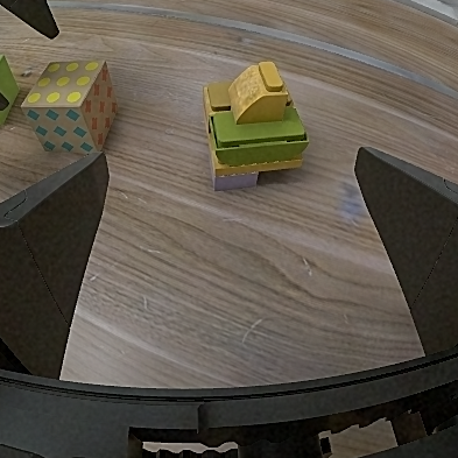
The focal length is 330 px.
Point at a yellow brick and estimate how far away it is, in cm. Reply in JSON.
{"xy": [268, 91], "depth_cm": 20.0}
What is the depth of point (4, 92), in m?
0.281
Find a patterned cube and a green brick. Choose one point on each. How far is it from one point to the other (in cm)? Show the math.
Patterned cube: pixel (87, 100), depth ≈ 23.1 cm
Green brick: pixel (283, 136), depth ≈ 21.3 cm
Offset across the image ≈ 14.4 cm
Depth offset = 23.1 - 21.3 = 1.8 cm
Distance = √(offset across the image² + depth offset²) = √(14.4² + 1.8²) = 14.5 cm
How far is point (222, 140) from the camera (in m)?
0.208
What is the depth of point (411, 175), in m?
0.082
